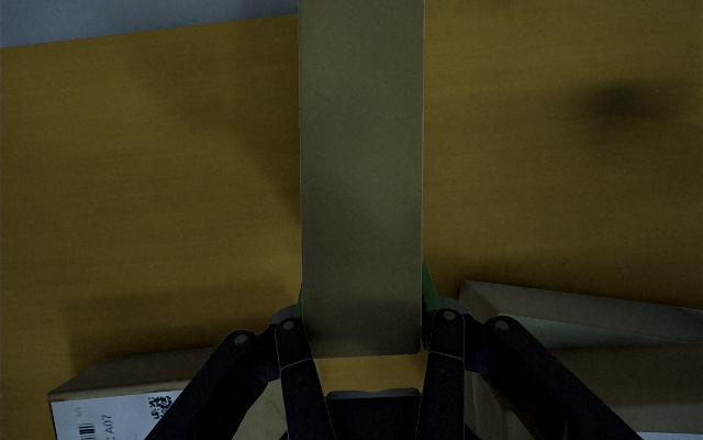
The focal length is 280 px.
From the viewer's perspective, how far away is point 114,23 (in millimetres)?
224

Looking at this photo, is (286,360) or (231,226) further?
(231,226)

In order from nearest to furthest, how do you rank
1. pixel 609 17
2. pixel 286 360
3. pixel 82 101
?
pixel 286 360 → pixel 609 17 → pixel 82 101

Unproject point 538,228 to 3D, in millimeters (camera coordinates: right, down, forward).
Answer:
(152, 7, 226)

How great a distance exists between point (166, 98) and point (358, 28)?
205mm

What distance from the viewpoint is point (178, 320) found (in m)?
0.248

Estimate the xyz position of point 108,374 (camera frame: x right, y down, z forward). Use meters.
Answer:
(-0.193, 0.123, 0.221)

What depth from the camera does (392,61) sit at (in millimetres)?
108

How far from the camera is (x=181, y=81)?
23.3cm

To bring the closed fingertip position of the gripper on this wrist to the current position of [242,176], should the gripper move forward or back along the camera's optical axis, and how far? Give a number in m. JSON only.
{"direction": "forward", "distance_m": 0.074}

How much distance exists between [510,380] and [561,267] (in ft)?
0.533

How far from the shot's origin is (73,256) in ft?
0.815

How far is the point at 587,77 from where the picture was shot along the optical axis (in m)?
0.216

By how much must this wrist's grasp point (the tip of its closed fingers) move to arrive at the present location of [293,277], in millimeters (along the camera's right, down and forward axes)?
(-58, 17, 78)

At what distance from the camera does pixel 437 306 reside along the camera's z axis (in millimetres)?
122

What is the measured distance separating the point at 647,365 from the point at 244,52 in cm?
33.4

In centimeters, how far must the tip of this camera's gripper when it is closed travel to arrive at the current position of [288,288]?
10.4

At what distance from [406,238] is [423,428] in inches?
2.42

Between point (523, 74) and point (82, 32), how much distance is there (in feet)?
1.184

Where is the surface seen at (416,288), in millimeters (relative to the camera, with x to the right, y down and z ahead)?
(27, 28, 114)

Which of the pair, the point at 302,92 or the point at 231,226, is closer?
the point at 302,92

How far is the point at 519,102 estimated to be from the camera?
220mm

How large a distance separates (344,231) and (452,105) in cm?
16.8

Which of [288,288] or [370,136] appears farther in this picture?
[288,288]

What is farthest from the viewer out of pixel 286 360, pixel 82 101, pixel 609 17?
pixel 82 101

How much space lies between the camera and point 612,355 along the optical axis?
0.508 feet

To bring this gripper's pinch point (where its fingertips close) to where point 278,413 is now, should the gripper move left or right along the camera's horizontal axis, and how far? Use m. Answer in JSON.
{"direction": "left", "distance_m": 0.060}
